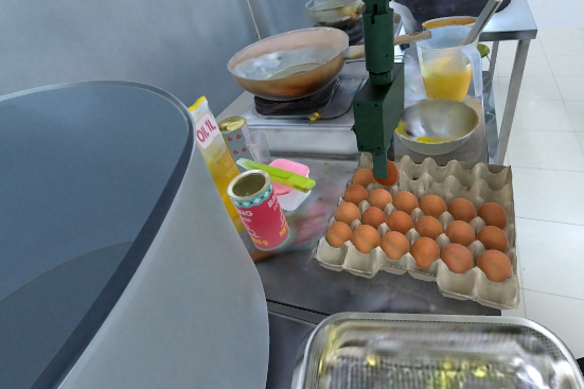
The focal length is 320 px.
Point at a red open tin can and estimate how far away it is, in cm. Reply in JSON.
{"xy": [252, 210], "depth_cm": 52.0}
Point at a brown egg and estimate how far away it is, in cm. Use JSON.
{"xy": [364, 240], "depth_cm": 51.1}
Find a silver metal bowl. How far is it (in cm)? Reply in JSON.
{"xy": [425, 136], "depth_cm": 77.9}
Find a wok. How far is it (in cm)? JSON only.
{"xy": [328, 49], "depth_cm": 87.2}
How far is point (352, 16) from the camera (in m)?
1.01
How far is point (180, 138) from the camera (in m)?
0.32
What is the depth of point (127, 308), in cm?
13.8
